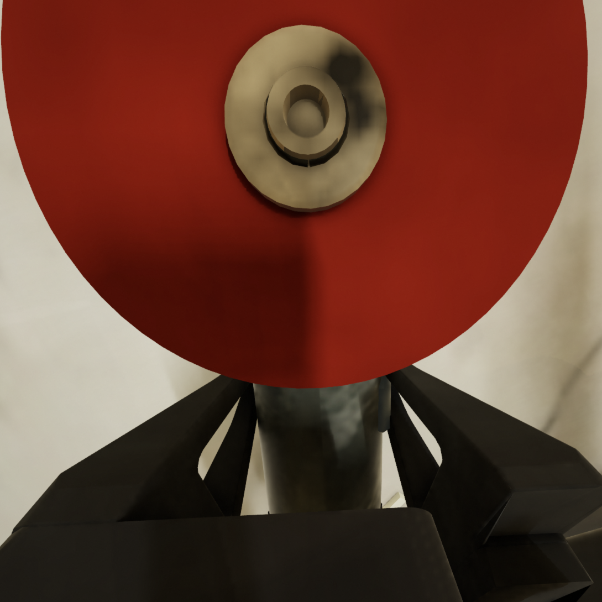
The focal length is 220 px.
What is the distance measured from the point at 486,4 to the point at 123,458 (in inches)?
4.16

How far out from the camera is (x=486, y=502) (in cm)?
4.0

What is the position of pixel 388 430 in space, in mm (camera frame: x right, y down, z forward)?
(39, 57, 93)

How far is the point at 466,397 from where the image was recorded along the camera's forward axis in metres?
0.057

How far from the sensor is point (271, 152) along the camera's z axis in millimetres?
37

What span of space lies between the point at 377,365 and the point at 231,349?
0.100ft

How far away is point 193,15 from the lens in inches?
1.46

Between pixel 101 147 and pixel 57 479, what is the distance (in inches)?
2.41

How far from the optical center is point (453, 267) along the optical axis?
0.041 m

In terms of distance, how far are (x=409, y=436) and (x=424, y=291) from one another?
7.4cm

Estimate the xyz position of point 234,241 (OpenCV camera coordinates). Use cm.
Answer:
(-1.2, -1.1, 4.3)

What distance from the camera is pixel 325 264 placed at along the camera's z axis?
0.140ft

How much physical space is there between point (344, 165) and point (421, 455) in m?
0.101

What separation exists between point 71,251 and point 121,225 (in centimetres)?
1.1

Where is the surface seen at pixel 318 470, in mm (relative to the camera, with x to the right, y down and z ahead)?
(8, 63, 82)

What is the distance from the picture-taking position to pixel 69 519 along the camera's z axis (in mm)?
39

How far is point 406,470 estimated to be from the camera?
3.09 inches

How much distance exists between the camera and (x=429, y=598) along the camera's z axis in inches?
1.03
